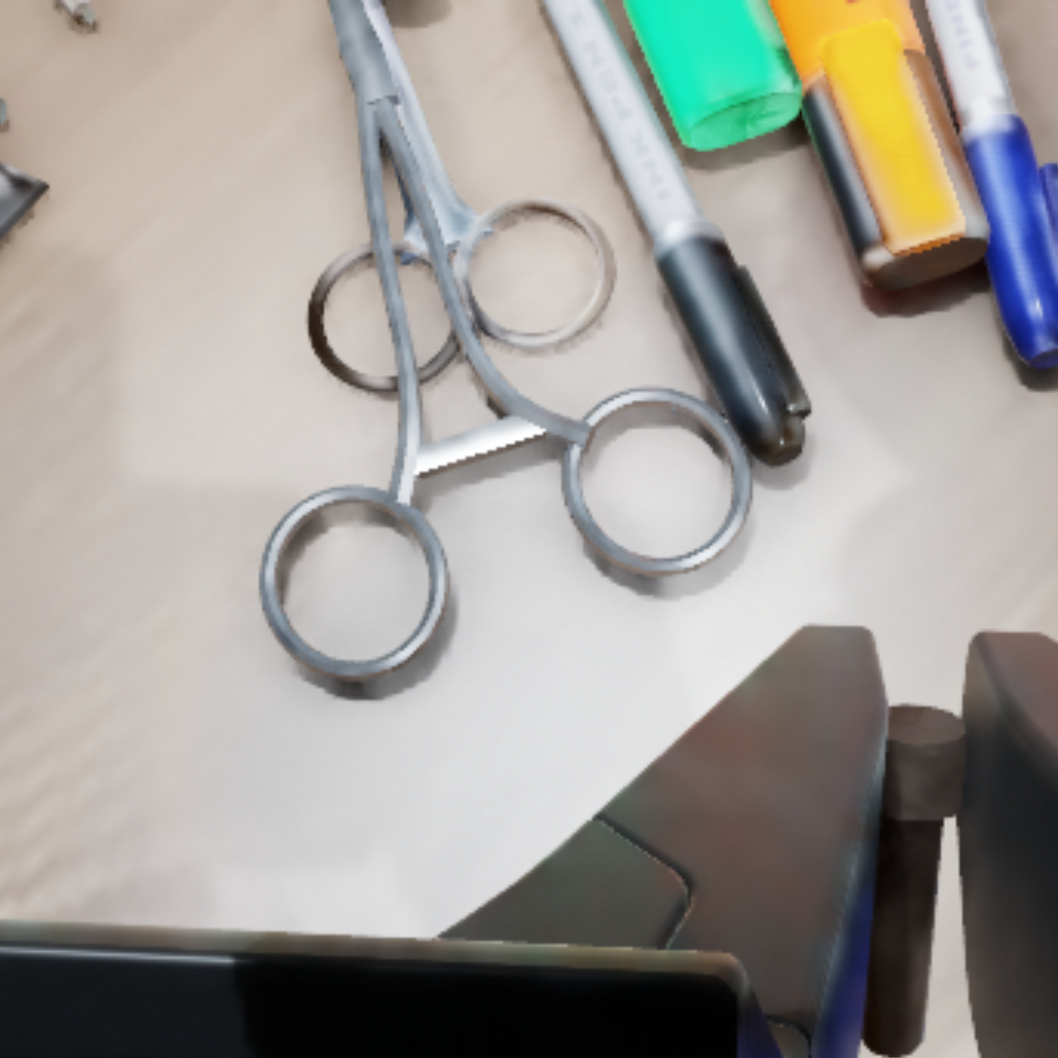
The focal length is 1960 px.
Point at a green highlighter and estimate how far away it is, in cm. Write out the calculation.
Location: (738, 72)
Endpoints: (657, 82), (780, 31)
Size in the image = √((780 − 657)² + (82 − 31)²) = 133 px
True size ≈ 2.3 cm
Distance = focal length × true size ÷ size in the image = 1960 × 2.3 ÷ 133 = 33.9 cm
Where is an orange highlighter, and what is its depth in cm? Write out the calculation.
Location: (886, 109)
Endpoints: (818, 152), (946, 106)
Size in the image = √((946 − 818)² + (152 − 106)²) = 136 px
True size ≈ 2.3 cm
Distance = focal length × true size ÷ size in the image = 1960 × 2.3 ÷ 136 = 33.1 cm
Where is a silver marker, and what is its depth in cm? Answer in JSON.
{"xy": [744, 374], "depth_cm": 32.6}
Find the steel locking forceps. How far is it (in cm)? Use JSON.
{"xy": [393, 501], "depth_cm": 32.9}
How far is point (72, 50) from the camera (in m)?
0.369
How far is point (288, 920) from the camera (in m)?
0.317
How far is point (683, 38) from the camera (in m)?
0.344
